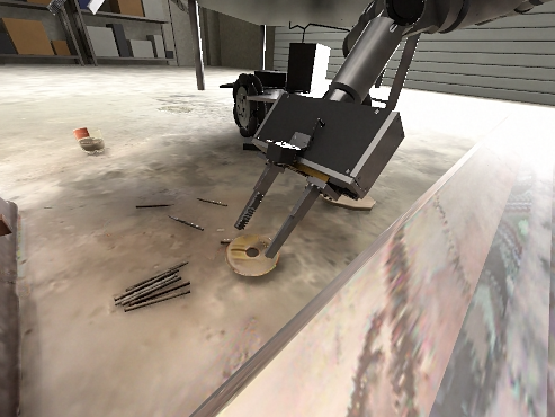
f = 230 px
**How far away from the viewer does the yellow small disc at pixel (234, 251) sit?**
0.288 m

**How far does the clear cup at pixel (94, 135) lie from the point of view of this shot?**
0.540 m

**how far is it the yellow small disc at pixel (234, 251) to the clear cup at pixel (94, 135)**
0.536 m

**Say the depth of point (7, 141).**
0.591 m

**How far are point (69, 313) and point (212, 1) from each other?**
0.631 m

